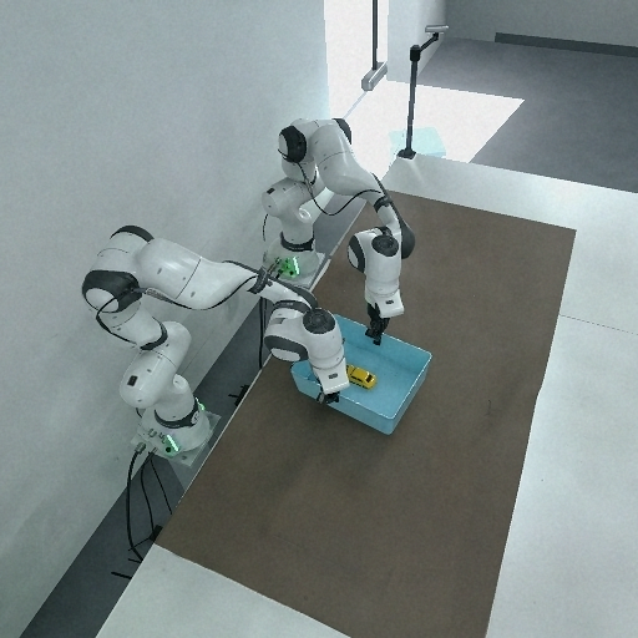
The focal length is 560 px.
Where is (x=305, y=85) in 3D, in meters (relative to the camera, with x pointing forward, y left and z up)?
(2.802, 0.066, 1.178)

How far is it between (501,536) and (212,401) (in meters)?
1.539

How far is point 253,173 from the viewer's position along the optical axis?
8.401 feet

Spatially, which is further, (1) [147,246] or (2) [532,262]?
(2) [532,262]

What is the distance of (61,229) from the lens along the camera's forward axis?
1.624m

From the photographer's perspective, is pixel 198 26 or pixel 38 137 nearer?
pixel 38 137

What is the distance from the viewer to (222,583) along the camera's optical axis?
4.291 ft

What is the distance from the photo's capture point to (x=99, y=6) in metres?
1.532

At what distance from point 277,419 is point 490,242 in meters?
1.051

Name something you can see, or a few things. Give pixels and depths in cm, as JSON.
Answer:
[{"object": "yellow toy car", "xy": [354, 371], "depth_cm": 157.9}]

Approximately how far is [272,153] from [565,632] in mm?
2216

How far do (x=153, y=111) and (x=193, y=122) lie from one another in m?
0.230

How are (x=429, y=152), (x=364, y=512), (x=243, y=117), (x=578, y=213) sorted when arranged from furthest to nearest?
(x=429, y=152), (x=243, y=117), (x=578, y=213), (x=364, y=512)

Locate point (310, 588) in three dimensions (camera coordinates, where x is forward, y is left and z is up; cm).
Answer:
(128.6, 1.9, -62.4)

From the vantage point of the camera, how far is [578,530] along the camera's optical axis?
1339 millimetres

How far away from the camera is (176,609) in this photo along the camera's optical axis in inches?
50.23

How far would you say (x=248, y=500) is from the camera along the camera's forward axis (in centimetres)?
144.1

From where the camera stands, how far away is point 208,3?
194.9 centimetres
